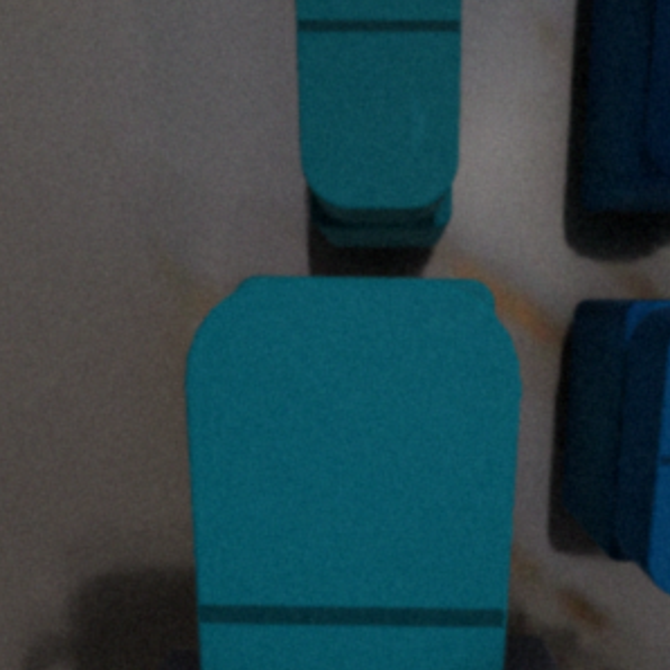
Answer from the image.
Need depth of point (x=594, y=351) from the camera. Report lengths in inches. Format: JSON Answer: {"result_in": 5.7}
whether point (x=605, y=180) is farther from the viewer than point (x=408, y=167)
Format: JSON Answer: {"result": true}
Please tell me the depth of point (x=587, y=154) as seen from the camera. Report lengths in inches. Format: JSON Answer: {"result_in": 6.2}
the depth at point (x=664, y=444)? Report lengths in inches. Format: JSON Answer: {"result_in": 4.2}
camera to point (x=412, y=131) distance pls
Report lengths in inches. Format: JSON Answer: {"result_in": 4.3}
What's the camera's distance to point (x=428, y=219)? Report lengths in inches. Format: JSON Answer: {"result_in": 5.1}
